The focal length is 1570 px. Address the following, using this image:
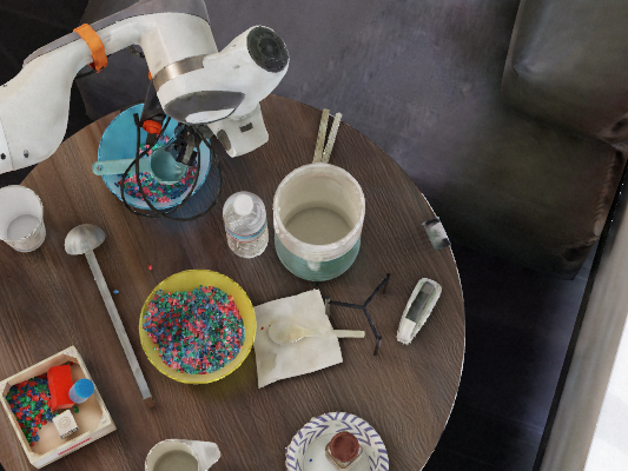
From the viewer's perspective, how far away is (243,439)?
2365 mm

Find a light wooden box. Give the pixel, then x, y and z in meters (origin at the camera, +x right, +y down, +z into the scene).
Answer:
(88, 422), at (-0.339, 0.282, 2.364)

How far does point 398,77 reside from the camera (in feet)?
10.57

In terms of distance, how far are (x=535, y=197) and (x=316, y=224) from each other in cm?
85.3

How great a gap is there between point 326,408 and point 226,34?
1124 mm

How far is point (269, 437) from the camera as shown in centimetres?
236.6

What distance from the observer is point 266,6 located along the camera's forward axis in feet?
10.71

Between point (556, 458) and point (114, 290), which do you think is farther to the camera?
point (556, 458)

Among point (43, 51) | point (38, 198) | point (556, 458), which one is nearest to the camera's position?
point (43, 51)

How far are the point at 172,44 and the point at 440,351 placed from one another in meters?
0.66

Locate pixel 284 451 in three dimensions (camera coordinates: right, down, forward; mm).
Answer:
(-44, 325, 2360)

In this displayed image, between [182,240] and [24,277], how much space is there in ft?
0.82

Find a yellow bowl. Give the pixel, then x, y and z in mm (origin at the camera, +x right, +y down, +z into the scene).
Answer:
(173, 283), at (-212, 72, 2375)

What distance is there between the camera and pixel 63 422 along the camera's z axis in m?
2.33

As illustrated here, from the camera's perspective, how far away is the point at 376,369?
2.39 meters

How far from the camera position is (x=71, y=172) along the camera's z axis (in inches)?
97.64

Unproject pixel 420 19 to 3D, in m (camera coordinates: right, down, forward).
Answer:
(0.220, -0.448, 3.255)

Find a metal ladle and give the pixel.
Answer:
(78, 239)

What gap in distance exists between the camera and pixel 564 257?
3.30m

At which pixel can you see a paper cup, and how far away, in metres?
(17, 209), 2.428 metres

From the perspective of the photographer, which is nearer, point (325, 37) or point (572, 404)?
point (572, 404)

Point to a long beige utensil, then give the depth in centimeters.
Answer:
(323,125), 249.6 centimeters
